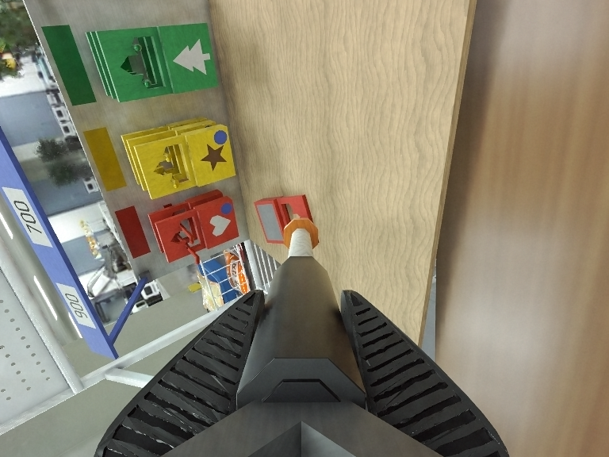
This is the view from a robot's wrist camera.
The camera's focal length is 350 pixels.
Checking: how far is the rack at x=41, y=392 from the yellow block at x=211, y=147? 47.3 cm.
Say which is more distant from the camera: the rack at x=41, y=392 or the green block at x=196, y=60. The rack.
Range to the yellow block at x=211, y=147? 42.7 cm.
